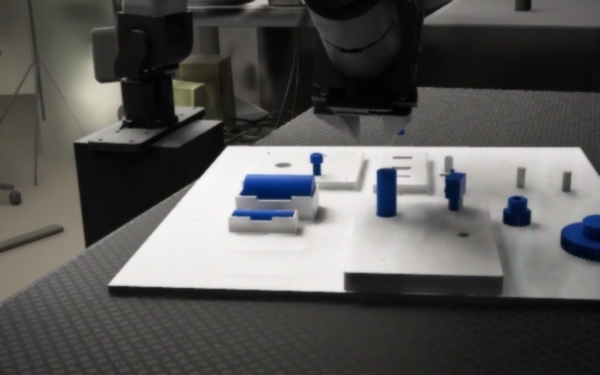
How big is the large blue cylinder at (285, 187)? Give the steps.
Physical size ≈ 6.1 cm
Edge pixels: (243, 187), (314, 187)
Size in the image = 314 − 243 = 71 px
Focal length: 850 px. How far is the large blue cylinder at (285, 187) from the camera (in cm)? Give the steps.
Depth = focal length × physical size ÷ size in the image = 850 × 6.1 ÷ 71 = 73.0 cm
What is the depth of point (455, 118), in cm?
108.2
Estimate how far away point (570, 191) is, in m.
0.762
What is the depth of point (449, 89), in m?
1.264
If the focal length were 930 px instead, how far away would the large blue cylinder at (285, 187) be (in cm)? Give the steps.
Depth = focal length × physical size ÷ size in the image = 930 × 6.1 ÷ 71 = 79.9 cm
